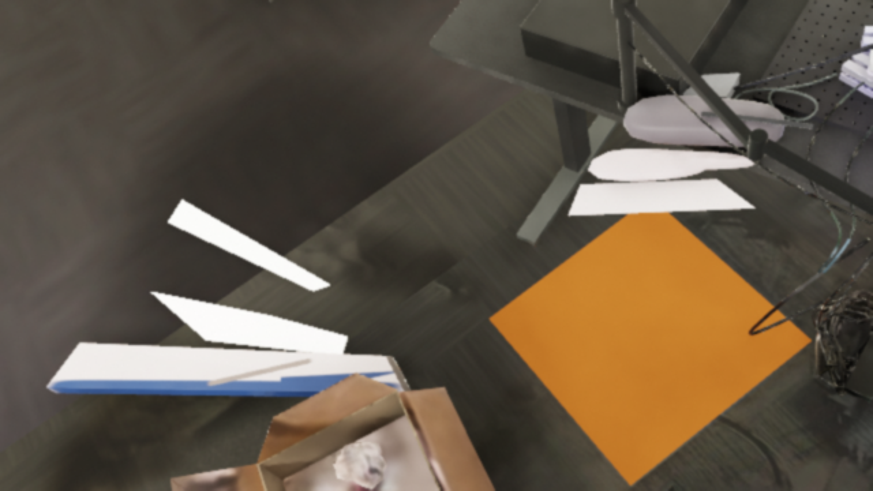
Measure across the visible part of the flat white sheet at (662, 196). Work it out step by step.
Physical size ≈ 29.4 cm
Edge pixels: (574, 200), (736, 193)
Size in the image = √((736 − 574)² + (200 − 193)²) = 162 px
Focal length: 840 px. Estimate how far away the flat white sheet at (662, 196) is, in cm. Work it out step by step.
Depth = focal length × physical size ÷ size in the image = 840 × 29.4 ÷ 162 = 152.4 cm
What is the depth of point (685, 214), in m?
2.445
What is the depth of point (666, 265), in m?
2.381
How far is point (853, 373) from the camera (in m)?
2.045
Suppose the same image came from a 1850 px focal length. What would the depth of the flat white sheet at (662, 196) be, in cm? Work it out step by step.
Depth = focal length × physical size ÷ size in the image = 1850 × 29.4 ÷ 162 = 335.7 cm
